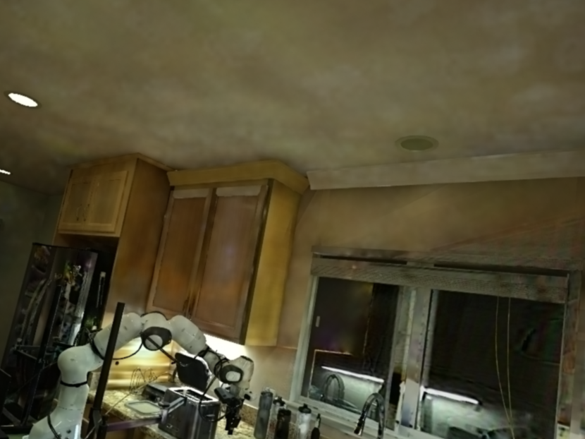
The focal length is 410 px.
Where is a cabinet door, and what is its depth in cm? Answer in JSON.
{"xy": [229, 204], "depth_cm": 244.5}
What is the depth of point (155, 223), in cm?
281.3
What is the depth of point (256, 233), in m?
2.250
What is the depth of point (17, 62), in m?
1.738
